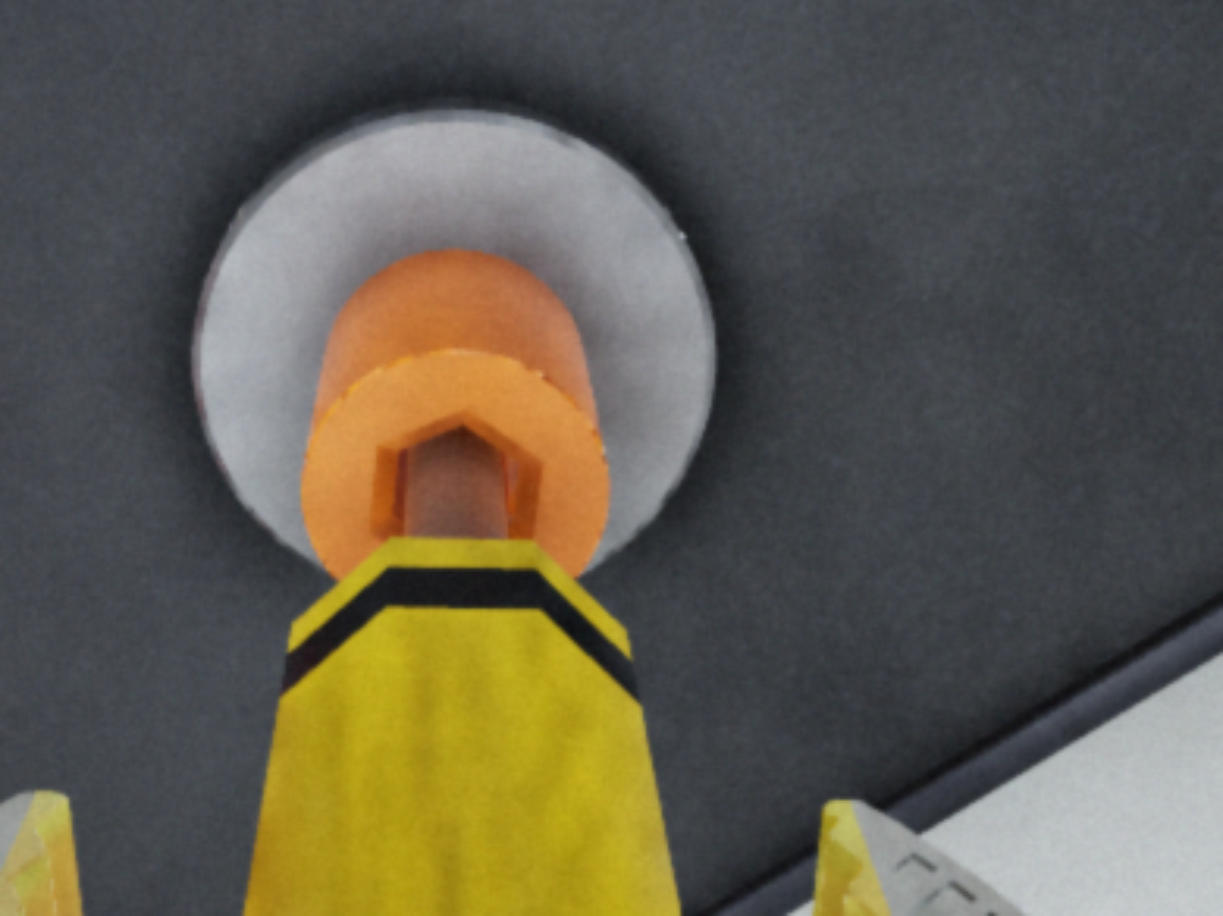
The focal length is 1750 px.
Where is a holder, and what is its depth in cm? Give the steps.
Location: (330, 287)
Edge pixels: (194, 342), (714, 335)
Apparent size = sqrt((714 - 194)^2 + (342 - 335)^2) = 520 px
Real size: about 5.5 cm
Depth = focal length * real size / apparent size = 1750 * 5.5 / 520 = 18.5 cm
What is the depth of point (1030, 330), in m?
0.194
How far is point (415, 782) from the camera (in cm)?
9.5
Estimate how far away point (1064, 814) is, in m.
0.246
